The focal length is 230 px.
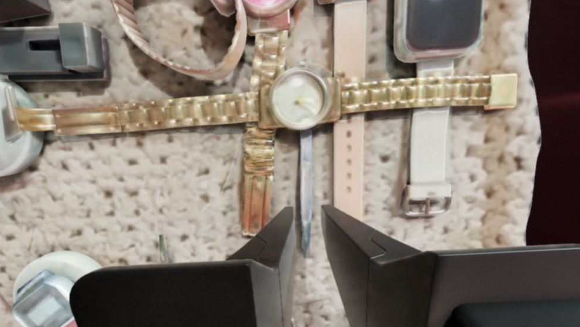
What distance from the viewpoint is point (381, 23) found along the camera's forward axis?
126mm

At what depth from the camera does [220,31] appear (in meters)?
0.13

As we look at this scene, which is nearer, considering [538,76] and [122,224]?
[122,224]

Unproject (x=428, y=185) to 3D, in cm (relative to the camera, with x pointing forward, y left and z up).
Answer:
(13.4, -7.8, -1.2)

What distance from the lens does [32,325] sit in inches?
5.14

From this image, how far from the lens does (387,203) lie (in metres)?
0.14

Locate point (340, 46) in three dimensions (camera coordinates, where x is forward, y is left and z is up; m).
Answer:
(0.124, -0.027, 0.062)

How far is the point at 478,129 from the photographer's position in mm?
135

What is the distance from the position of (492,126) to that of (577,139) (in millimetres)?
106

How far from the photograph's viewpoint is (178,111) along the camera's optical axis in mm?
127

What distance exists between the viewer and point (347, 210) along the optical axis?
0.450 ft

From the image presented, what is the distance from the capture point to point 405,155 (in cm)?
13.6

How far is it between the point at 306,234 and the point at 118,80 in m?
0.14

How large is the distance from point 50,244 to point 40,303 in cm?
3.2

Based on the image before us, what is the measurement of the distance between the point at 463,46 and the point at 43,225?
0.26 metres

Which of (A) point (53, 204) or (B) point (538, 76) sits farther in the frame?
(B) point (538, 76)
